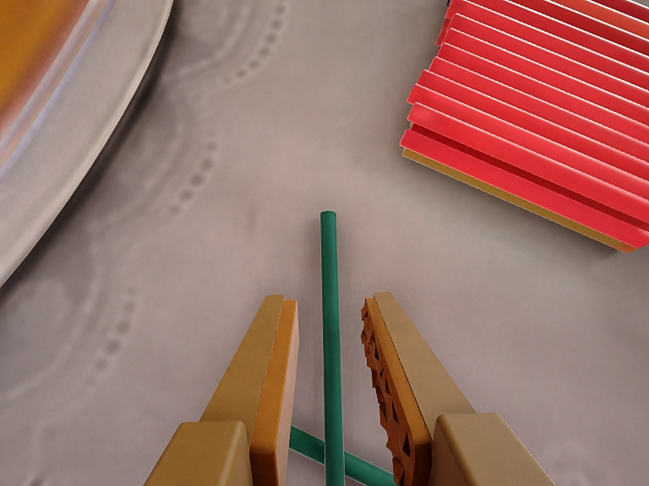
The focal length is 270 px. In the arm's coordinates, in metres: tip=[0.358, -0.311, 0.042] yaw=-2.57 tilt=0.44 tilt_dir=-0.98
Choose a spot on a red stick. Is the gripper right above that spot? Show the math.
Red stick: at (611, 33)
Spot straight below the gripper: (328, 314)
Offset right in the picture ≈ 0.084 m
Offset up in the picture ≈ 0.078 m
Picture right, in the arm's axes = (cos(yaw), sin(yaw)) = (cos(-2.57), sin(-2.57)) = (-0.841, -0.541)
Picture up, in the arm's axes = (-sin(yaw), cos(yaw)) = (0.541, -0.841)
Move = offset right · picture right + offset up · picture up = 0.084 · (-0.841, -0.541) + 0.078 · (0.541, -0.841) = (-0.028, -0.111) m
New position = tip + move = (0.358, -0.311) + (-0.028, -0.111) = (0.330, -0.422) m
Distance to move = √((-0.028)² + (-0.111)²) = 0.114 m
Lined up (within 0.02 m)? 0.114 ≥ 0.02, so no
